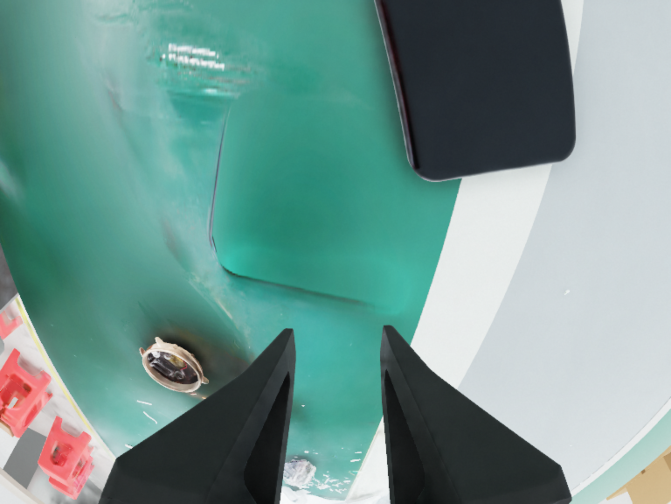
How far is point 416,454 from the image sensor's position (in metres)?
0.083

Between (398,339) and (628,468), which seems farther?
(628,468)

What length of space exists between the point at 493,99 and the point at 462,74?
0.016m

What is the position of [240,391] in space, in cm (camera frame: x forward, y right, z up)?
(6.9, -2.1, -3.1)

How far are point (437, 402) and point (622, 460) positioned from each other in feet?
2.278

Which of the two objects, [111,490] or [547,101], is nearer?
[111,490]

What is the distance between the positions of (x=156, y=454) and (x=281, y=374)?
4.8cm

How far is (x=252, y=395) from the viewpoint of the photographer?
0.221ft

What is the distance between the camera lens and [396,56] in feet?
0.359

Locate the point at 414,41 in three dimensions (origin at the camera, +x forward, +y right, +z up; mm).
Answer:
(105, 29, 78)

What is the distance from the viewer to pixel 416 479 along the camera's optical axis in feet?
0.257

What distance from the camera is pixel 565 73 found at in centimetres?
10.4

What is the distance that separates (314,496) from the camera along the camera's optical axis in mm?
319

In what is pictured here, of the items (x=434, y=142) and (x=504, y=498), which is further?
(x=434, y=142)

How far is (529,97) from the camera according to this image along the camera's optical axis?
0.111 meters

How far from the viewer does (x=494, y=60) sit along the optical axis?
0.347 ft

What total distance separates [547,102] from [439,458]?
0.136m
